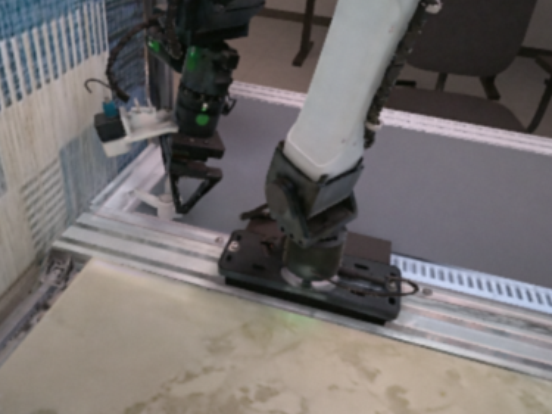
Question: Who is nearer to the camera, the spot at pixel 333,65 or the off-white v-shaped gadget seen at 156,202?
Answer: spot at pixel 333,65

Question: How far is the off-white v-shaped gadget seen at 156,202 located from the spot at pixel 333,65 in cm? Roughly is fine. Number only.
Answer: 32

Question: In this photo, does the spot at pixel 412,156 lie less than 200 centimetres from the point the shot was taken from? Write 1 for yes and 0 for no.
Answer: 1

